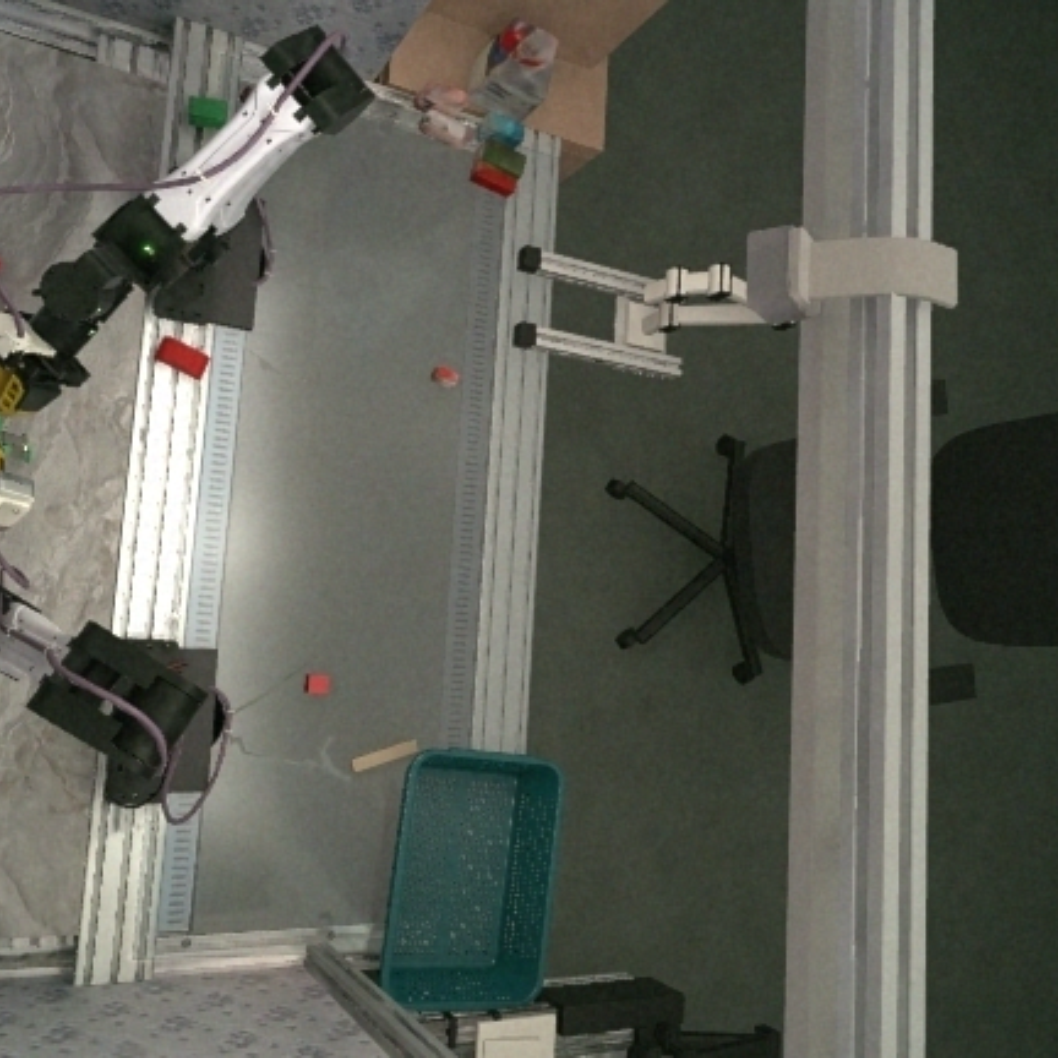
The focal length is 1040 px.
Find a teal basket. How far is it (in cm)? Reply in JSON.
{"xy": [468, 767], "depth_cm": 148.0}
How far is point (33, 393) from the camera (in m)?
1.092
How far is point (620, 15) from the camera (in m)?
1.549
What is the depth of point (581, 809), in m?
2.460
